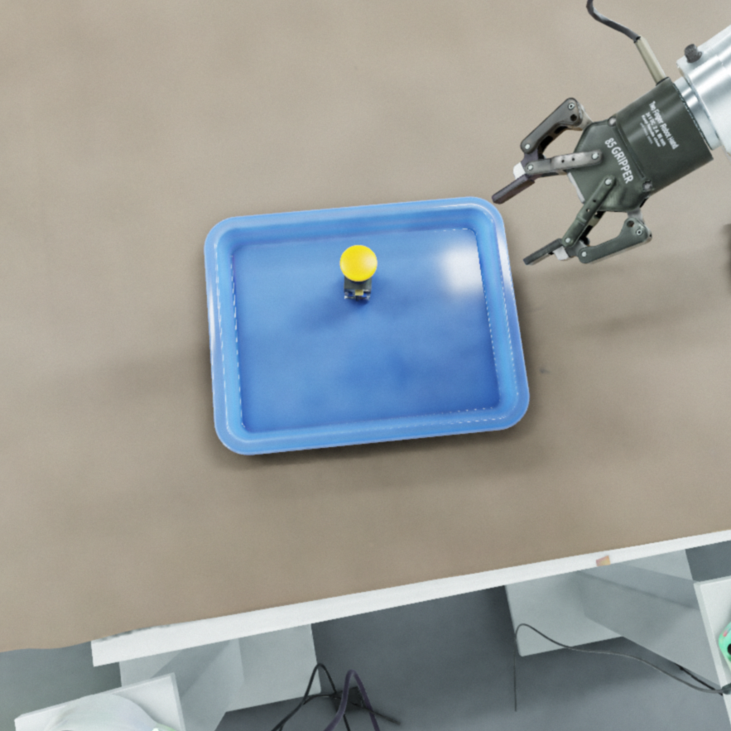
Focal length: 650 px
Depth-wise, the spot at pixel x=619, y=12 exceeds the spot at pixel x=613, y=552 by 13 centimetres.
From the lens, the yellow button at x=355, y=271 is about 65 centimetres away.
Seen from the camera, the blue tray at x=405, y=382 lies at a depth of 71 centimetres.
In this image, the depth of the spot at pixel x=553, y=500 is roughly 69 centimetres.
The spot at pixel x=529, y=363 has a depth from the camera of 72 centimetres.
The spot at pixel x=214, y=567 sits 67 centimetres from the camera.
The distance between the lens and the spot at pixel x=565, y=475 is 70 centimetres.
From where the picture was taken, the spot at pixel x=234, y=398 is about 69 centimetres away.
